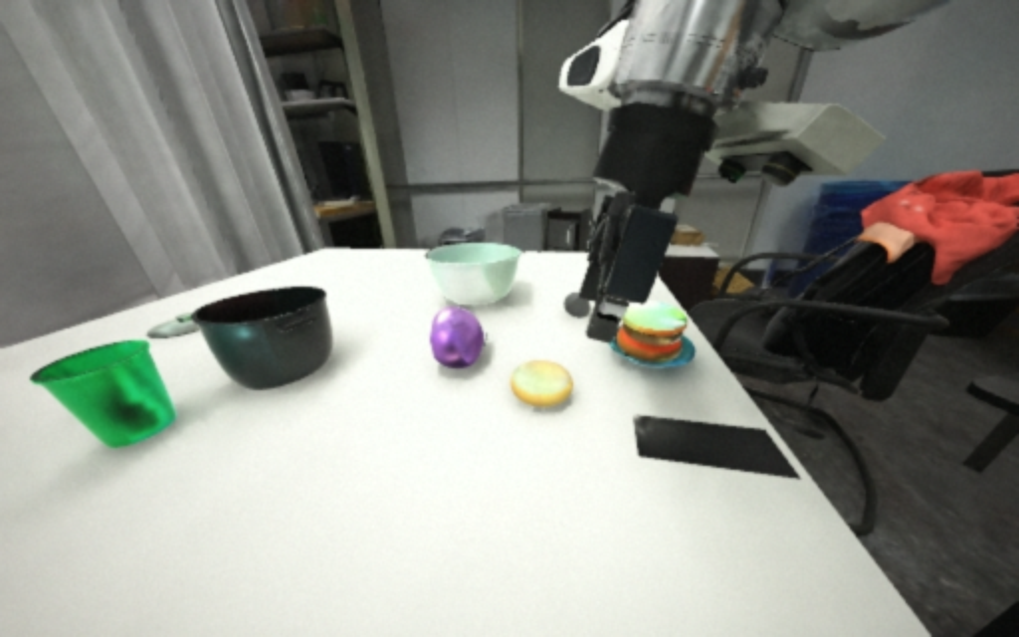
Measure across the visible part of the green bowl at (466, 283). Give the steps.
True size ≈ 13.4 cm
Edges: (432, 273), (515, 273)
Apparent size = 515 - 432 = 83 px
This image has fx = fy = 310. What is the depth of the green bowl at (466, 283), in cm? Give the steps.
Depth = focal length · true size / apparent size = 310 · 13.4 / 83 = 50.0 cm
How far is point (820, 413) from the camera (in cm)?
129.9
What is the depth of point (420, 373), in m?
0.347
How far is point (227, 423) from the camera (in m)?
0.285
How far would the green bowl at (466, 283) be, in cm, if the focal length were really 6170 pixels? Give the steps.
Depth = focal length · true size / apparent size = 6170 · 13.4 / 83 = 996.1 cm
